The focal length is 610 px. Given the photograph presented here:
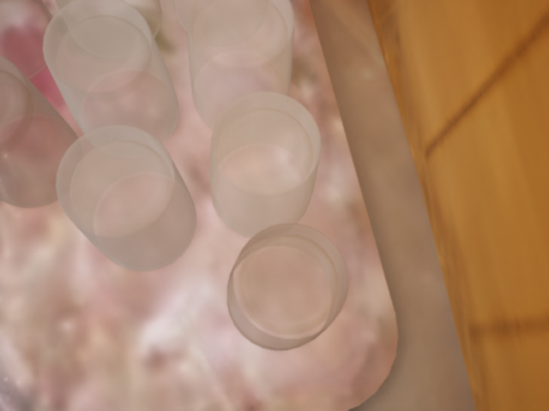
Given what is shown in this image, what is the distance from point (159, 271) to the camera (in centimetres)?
34.4

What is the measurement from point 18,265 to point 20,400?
2.89 inches

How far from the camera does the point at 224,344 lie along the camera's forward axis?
1.104 ft

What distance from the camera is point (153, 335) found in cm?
33.6

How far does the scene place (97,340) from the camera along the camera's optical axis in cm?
33.3

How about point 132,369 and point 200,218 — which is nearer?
point 132,369

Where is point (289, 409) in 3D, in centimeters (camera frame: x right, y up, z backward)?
(0.8, -10.8, -32.0)

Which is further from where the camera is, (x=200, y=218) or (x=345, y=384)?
(x=200, y=218)

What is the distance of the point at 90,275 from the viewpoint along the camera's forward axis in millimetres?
341

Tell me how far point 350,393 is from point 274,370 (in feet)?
0.142

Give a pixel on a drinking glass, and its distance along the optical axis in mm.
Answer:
[283,266], 263 mm

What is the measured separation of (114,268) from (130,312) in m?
0.027

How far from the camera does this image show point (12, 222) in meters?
0.346

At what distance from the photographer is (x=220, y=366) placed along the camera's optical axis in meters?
0.334

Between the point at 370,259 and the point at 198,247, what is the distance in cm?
9.8

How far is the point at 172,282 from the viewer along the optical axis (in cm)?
34.3

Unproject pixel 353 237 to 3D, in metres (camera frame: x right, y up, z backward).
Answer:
(0.045, -0.018, -0.347)
